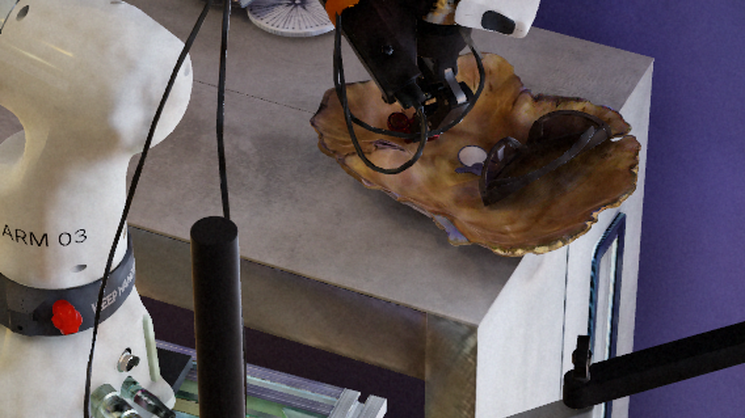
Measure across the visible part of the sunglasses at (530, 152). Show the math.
True size ≈ 12.7 cm
Opposite edges: (478, 182), (595, 115)
Size in pixels = √((595 − 478)² + (182 − 115)²) = 135 px
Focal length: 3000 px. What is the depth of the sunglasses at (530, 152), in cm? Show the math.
Depth = focal length × true size ÷ size in pixels = 3000 × 12.7 ÷ 135 = 282.2 cm
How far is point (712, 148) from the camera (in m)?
3.045
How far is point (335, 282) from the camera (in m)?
2.694
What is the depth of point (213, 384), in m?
1.925
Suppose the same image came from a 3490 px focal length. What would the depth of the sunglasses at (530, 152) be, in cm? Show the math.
Depth = focal length × true size ÷ size in pixels = 3490 × 12.7 ÷ 135 = 328.3 cm
